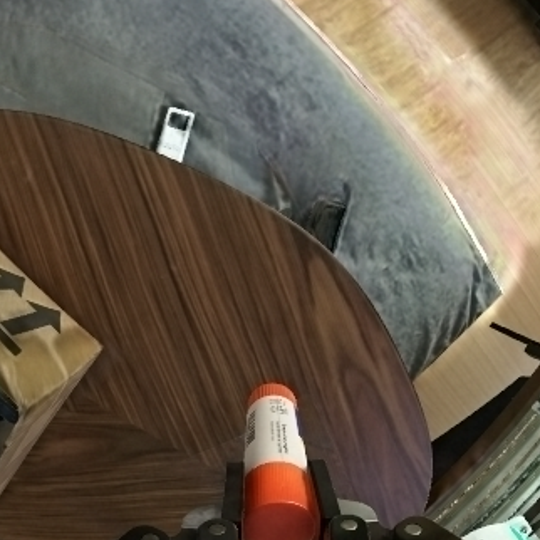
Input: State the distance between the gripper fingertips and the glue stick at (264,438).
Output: approx. 2.0 cm
